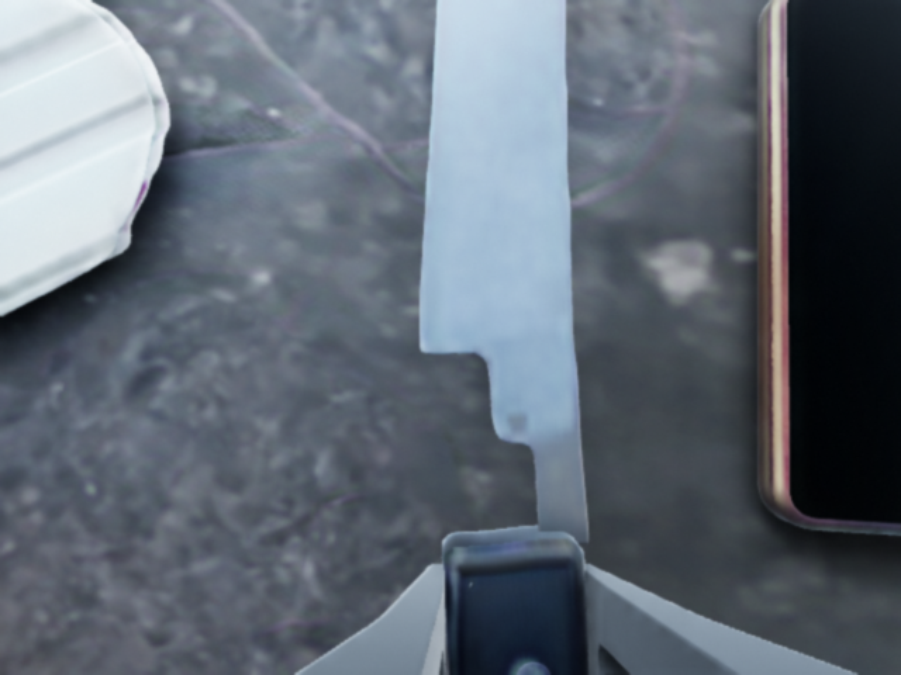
displacement to the white fan blade @ <159, 99>, fingertip origin, gripper axes
Report lengths in cm. -> 10.8 cm to the left / 12.6 cm up / 6.8 cm forward
